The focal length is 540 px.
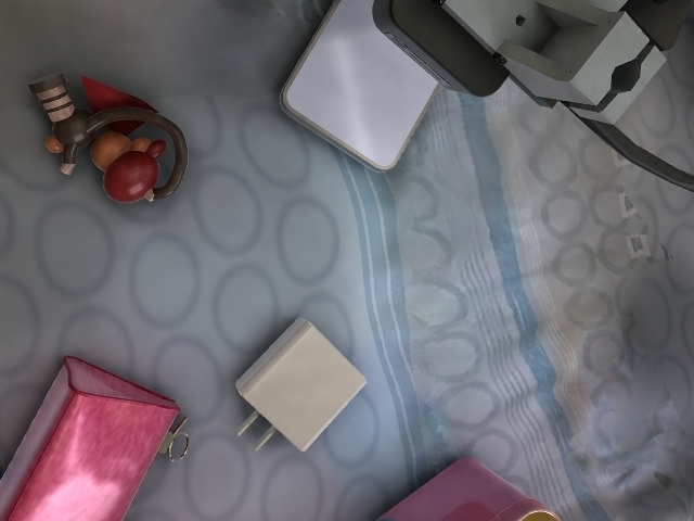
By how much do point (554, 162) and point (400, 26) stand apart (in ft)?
0.73

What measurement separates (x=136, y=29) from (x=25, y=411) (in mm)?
200

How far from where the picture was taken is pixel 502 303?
1.102ft

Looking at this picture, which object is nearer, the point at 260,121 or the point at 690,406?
the point at 260,121

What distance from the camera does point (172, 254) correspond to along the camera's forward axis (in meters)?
0.29

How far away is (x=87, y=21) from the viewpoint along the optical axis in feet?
0.90

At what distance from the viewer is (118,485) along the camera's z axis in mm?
253

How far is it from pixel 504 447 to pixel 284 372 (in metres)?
0.15

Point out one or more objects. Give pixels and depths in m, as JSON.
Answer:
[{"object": "pink triangular pouch", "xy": [81, 411], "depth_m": 0.232}, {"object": "white charger plug", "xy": [326, 382], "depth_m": 0.285}]

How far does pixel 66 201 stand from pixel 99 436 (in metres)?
0.12

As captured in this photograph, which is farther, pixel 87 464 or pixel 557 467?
pixel 557 467

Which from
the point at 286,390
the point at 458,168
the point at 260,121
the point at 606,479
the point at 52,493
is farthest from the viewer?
the point at 606,479

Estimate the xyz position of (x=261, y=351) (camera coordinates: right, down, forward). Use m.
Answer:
(-0.047, 0.050, 0.301)

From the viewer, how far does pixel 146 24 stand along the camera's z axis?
0.915ft

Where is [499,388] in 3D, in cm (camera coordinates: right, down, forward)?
(9.3, 7.8, 33.3)

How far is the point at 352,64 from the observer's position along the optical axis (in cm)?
30.1

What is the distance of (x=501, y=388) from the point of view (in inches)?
13.14

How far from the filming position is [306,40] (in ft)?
0.99
